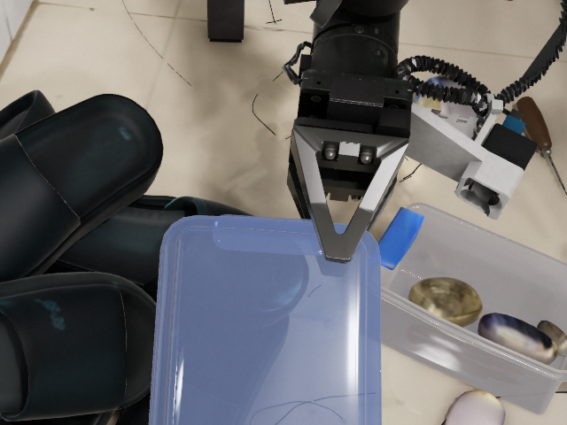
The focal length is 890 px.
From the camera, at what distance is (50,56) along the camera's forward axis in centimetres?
103.1

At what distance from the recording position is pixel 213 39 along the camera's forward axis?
1.057m

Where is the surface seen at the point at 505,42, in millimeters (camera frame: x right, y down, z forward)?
(270, -207, 1085)

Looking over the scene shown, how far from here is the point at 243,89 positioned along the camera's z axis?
1.008 metres

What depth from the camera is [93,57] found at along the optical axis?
3.389 feet

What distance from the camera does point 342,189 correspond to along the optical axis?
55.2cm

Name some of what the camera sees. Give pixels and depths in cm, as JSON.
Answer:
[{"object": "awl", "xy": [535, 117], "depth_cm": 96.8}]

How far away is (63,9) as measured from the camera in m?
1.087

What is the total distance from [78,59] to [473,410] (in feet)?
1.955

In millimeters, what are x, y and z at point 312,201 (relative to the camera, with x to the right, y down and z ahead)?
(16, -6, 512)

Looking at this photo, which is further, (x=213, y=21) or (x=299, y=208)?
(x=213, y=21)

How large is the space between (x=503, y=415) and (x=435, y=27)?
53.2 cm

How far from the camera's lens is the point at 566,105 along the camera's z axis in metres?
1.016

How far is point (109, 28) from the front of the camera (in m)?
1.067

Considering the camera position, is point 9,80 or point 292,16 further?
point 292,16

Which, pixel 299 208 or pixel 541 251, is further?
pixel 541 251

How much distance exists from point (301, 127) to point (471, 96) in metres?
0.107

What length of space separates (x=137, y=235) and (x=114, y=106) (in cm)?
11.4
